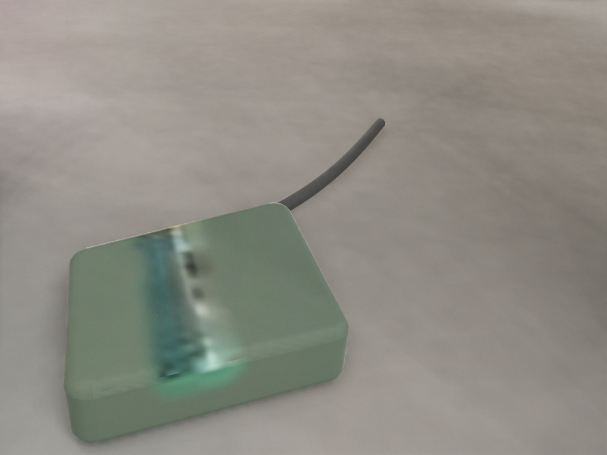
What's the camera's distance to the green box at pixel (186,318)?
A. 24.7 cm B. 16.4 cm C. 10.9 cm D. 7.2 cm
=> B.
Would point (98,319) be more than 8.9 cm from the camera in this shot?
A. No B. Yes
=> B.
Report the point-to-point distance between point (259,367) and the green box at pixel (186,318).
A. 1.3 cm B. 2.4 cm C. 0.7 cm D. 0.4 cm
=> B.
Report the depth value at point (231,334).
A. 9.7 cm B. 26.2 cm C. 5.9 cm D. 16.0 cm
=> D.
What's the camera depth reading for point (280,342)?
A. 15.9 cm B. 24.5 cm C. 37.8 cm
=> A.
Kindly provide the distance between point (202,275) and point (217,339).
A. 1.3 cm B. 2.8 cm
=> B.
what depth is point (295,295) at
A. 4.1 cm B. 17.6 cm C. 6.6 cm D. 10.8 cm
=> B.
